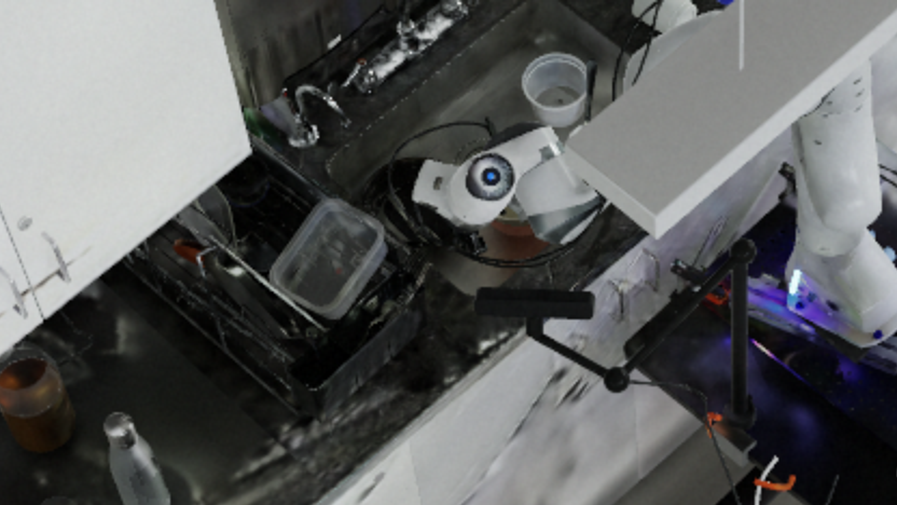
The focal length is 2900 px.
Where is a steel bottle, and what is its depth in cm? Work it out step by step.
Pixel: (141, 460)
Edges: (112, 475), (155, 459)
Size in pixels = √((155 - 112)² + (475 - 459)²) = 46 px
Actual size ≈ 7.0 cm
Distance from the camera = focal length · actual size / size in pixels = 2900 · 7.0 / 46 = 441.3 cm
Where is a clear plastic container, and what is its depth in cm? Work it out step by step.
Pixel: (333, 277)
Edges: (299, 301), (364, 211)
Size in pixels = √((364 - 299)² + (301 - 211)²) = 111 px
Actual size ≈ 17.6 cm
Distance from the camera = focal length · actual size / size in pixels = 2900 · 17.6 / 111 = 459.8 cm
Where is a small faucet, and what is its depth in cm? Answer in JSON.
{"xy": [305, 126], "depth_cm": 483.2}
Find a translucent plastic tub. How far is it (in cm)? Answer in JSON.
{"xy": [544, 87], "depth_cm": 506.4}
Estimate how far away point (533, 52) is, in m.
5.097
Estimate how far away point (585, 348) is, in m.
4.934
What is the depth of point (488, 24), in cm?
496.1
